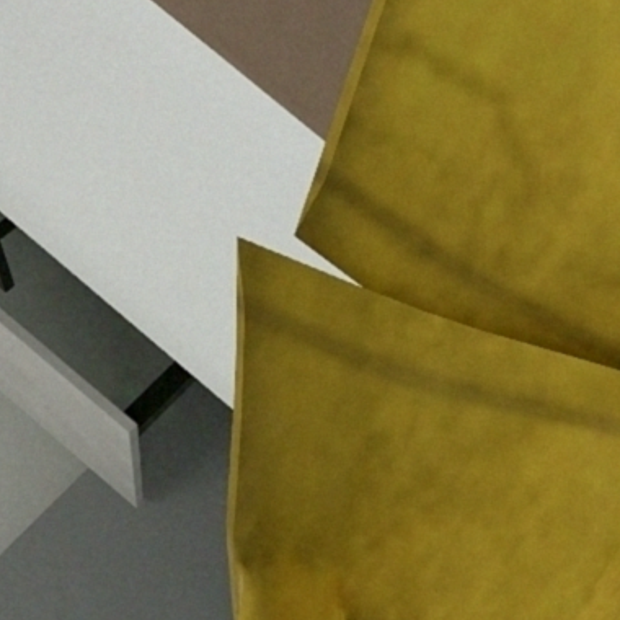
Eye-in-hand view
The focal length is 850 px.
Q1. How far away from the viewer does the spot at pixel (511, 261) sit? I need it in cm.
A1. The depth is 9.5 cm.

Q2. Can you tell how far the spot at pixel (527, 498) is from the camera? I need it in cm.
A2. Approximately 9.7 cm.

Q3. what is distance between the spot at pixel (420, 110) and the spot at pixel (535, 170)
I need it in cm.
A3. roughly 1.5 cm

